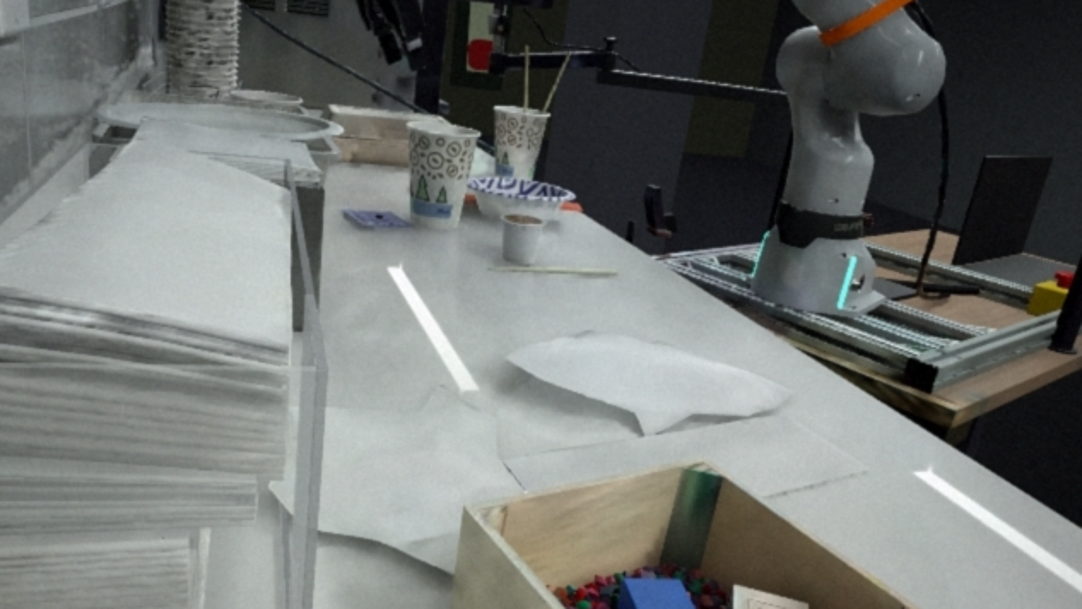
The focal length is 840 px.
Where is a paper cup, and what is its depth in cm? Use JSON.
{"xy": [431, 183], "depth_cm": 98.5}
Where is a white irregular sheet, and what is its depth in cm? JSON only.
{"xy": [703, 387], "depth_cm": 60.9}
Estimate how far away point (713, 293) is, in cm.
130.2
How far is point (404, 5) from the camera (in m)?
0.988
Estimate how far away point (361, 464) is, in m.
0.466
